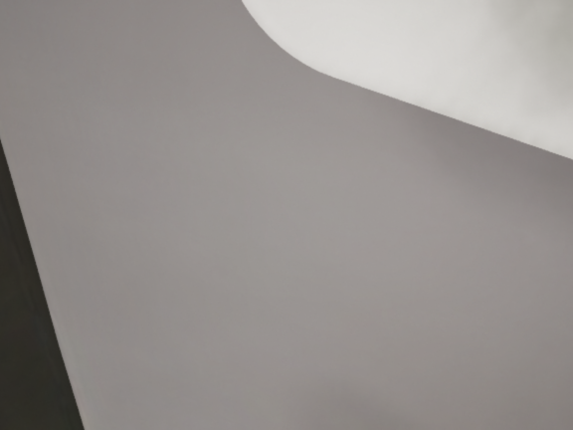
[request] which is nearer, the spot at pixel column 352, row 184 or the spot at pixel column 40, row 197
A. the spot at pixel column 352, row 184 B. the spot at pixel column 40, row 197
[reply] A
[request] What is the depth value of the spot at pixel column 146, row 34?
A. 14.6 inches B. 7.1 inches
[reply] A
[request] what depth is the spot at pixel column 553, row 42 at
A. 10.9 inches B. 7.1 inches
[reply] B
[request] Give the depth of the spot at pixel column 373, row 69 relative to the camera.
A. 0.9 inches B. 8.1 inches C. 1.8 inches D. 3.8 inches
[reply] B
